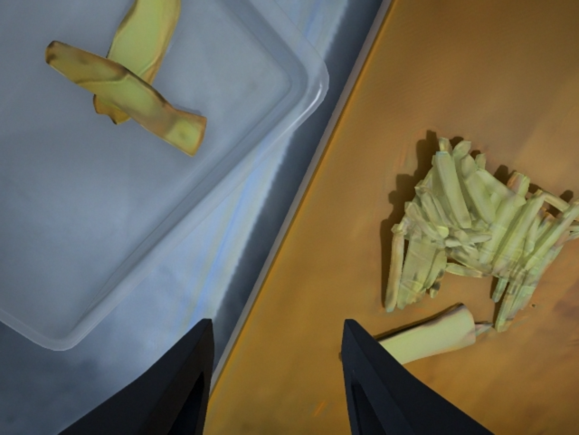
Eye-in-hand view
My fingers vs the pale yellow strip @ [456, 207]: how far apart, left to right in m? Right 0.082 meters
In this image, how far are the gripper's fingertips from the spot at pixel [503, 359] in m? 0.178 meters
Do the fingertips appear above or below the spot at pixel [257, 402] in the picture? Above
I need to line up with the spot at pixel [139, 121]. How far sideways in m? Left 0.070 meters
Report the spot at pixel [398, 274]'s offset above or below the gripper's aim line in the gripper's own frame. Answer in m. Down 0.026 meters
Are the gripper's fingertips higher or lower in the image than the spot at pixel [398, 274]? Lower
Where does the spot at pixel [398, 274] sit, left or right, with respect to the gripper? Right
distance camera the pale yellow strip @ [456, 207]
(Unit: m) 0.160 meters
